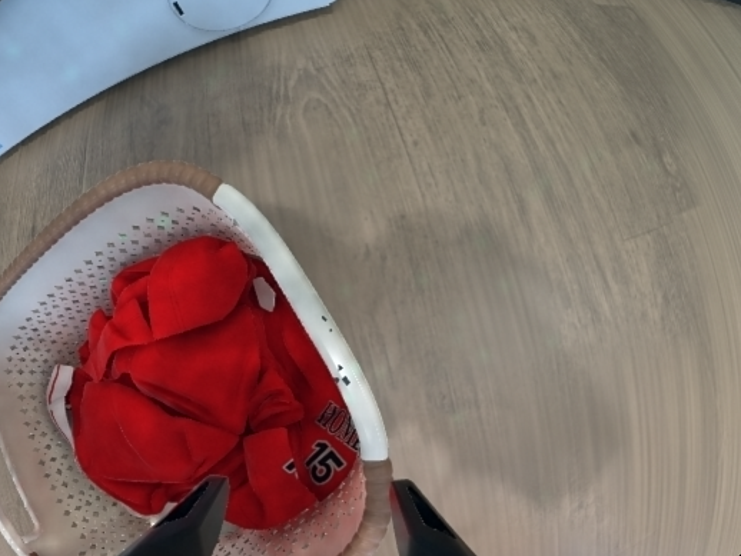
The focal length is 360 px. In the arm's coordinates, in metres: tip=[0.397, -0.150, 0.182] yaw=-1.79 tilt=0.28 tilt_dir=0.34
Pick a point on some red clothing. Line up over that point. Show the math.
Red clothing: at (200, 350)
Going straight down, the gripper lands at: (357, 389)
Offset right in the picture: about -0.094 m
Offset up in the picture: about 0.027 m
Picture right, in the arm's axes = (cos(yaw), sin(yaw)) = (cos(-1.79), sin(-1.79)) = (-0.217, -0.976)
Picture up, in the arm's axes = (-sin(yaw), cos(yaw)) = (0.976, -0.217)
Move = offset right * picture right + offset up * picture up = -0.094 * (-0.217, -0.976) + 0.027 * (0.976, -0.217) = (0.047, 0.086) m
Target = tip + move = (0.397, -0.150) + (0.047, 0.086) = (0.444, -0.064) m
Distance to move = sqrt(0.047^2 + 0.086^2) = 0.098 m
Lined up already (within 0.02 m)? 0.098 >= 0.02, so no
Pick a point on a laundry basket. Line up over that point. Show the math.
Laundry basket: at (176, 189)
Going straight down, the gripper lands at: (357, 389)
Offset right in the picture: about -0.085 m
Offset up in the picture: about 0.112 m
Picture right, in the arm's axes = (cos(yaw), sin(yaw)) = (cos(-1.79), sin(-1.79)) = (-0.217, -0.976)
Picture up, in the arm's axes = (-sin(yaw), cos(yaw)) = (0.976, -0.217)
Move = offset right * picture right + offset up * picture up = -0.085 * (-0.217, -0.976) + 0.112 * (0.976, -0.217) = (0.128, 0.059) m
Target = tip + move = (0.397, -0.150) + (0.128, 0.059) = (0.525, -0.091) m
Distance to move = sqrt(0.128^2 + 0.059^2) = 0.141 m
Lined up already (within 0.02 m)? 0.141 >= 0.02, so no
